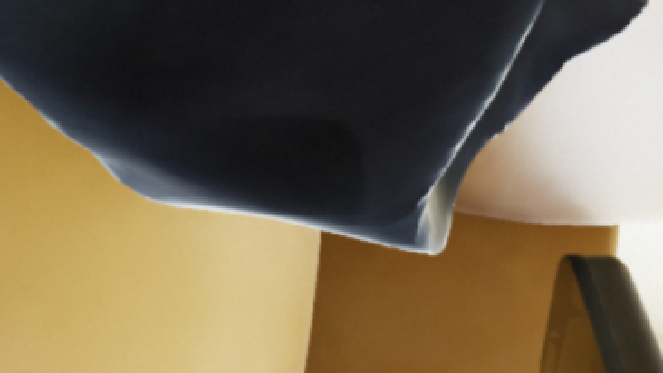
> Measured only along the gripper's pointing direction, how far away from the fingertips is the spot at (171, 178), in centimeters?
1.5
